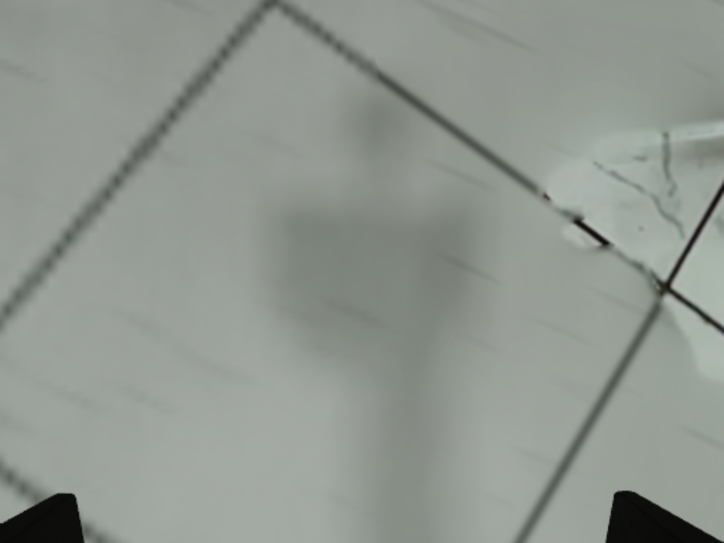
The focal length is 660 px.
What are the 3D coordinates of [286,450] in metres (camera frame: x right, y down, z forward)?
(-0.054, 0.127, 0.468)

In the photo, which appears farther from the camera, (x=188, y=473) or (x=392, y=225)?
(x=392, y=225)

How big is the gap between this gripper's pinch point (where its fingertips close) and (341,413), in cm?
37.1

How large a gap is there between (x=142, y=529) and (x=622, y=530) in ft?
1.352

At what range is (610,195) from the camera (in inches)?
21.10

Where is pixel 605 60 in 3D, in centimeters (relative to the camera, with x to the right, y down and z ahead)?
(20.5, -17.8, 55.6)

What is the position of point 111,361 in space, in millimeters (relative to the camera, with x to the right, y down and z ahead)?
(-175, 63, 461)

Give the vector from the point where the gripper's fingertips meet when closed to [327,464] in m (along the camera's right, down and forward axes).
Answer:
(-0.022, 0.095, 0.359)

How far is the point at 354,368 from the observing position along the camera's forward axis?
48.4cm

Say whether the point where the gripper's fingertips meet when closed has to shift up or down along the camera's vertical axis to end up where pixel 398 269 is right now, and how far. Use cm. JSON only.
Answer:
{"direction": "up", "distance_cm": 4.4}

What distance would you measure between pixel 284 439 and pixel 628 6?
1.505 ft

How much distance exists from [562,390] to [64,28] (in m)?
0.464

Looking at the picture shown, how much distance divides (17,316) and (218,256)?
142 mm

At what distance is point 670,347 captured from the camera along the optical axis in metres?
0.522

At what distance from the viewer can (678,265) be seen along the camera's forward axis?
535mm

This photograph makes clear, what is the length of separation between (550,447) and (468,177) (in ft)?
0.708

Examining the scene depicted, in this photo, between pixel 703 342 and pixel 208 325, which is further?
pixel 703 342

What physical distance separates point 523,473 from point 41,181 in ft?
1.347

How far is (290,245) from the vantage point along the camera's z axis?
0.492m

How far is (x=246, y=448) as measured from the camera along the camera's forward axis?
46.5 centimetres

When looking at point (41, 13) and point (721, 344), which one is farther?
point (721, 344)

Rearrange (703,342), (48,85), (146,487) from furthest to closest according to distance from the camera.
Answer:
(703,342) → (48,85) → (146,487)

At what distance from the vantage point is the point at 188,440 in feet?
1.510

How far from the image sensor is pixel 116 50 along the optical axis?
49.8 centimetres

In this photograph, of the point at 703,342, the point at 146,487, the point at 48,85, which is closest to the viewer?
the point at 146,487

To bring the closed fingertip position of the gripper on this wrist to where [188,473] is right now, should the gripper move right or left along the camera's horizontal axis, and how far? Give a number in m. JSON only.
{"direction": "left", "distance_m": 0.117}

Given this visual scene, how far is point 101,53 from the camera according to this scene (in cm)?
49.6
